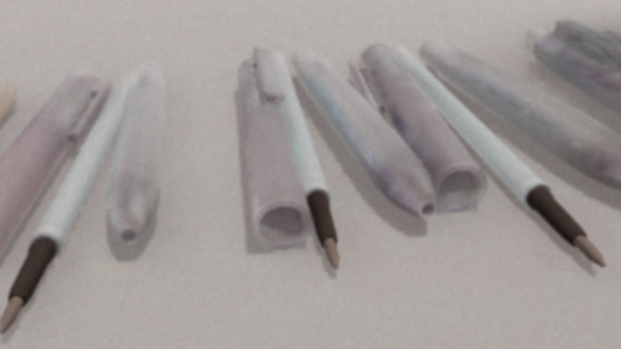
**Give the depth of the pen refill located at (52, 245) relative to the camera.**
9.9 cm

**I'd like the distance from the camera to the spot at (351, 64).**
16.6 cm

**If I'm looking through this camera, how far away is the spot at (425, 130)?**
11.8 cm

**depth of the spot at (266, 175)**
10.4 cm

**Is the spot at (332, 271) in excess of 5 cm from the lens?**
Yes

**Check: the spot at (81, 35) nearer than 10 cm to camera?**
No

